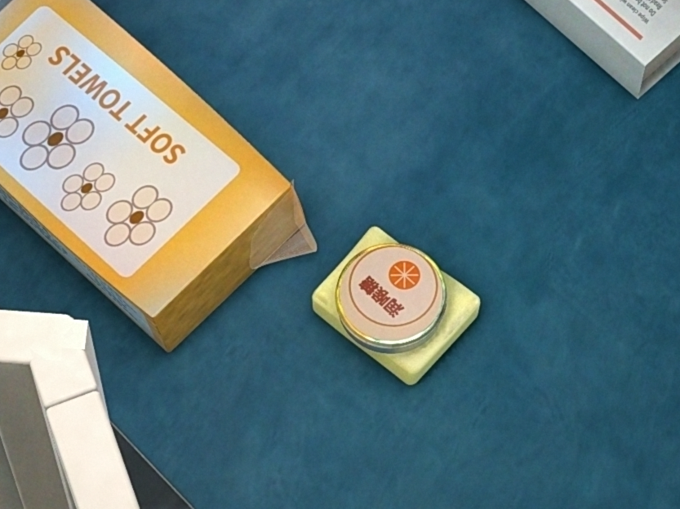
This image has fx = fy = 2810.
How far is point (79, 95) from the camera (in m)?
1.976
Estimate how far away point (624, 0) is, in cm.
204.1
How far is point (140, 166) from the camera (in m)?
1.953
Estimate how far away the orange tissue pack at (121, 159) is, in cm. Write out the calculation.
Physical size ≈ 14.7 cm
Edges: (47, 241), (188, 87)
Size in pixels = √((188 − 47)² + (241 − 87)²) = 209 px
Distance from the camera = focal length × physical size / size in pixels = 2810 × 14.7 / 209 = 197.6 cm
